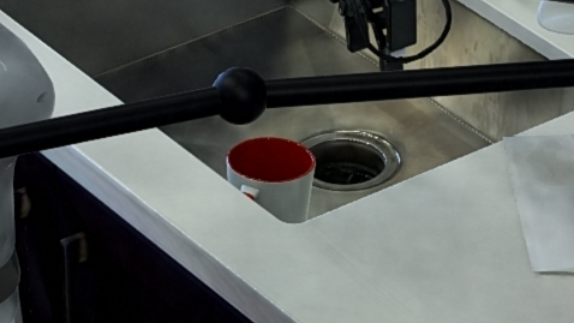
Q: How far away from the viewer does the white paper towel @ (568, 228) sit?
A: 3.01 meters
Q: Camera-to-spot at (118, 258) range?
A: 3.14 meters
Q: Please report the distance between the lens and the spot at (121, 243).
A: 3.12 meters
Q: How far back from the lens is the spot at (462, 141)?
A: 3.45 meters
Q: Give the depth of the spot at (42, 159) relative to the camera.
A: 3.20 meters
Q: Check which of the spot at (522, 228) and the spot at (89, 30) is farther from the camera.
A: The spot at (89, 30)
